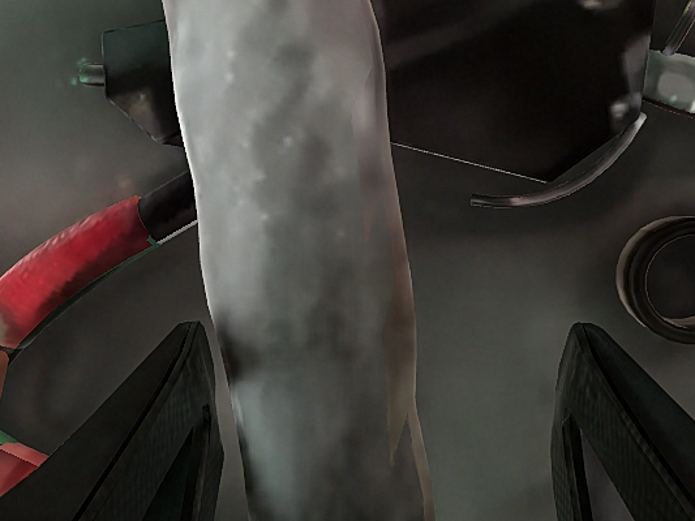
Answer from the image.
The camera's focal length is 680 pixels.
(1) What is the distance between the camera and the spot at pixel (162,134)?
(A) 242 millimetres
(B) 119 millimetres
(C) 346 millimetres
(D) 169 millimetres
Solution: D
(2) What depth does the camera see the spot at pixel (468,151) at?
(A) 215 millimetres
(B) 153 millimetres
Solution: B
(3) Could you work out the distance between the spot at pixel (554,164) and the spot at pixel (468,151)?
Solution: 19 millimetres.
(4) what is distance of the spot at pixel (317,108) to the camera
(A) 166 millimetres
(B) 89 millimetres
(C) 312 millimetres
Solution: B
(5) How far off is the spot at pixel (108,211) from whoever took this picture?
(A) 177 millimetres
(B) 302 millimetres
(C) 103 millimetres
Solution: A
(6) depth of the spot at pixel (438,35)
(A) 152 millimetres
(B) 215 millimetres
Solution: A
